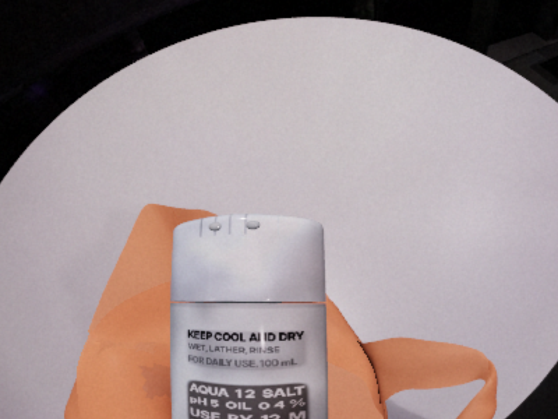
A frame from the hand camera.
the spot at pixel (465, 119) distance from viewpoint ... 0.38 metres
camera range to the spot at pixel (249, 409) ... 0.08 metres
the spot at pixel (346, 63) range from camera ... 0.47 metres
greater camera distance (the spot at pixel (463, 131), the spot at pixel (307, 291)) ... the spot at pixel (463, 131)
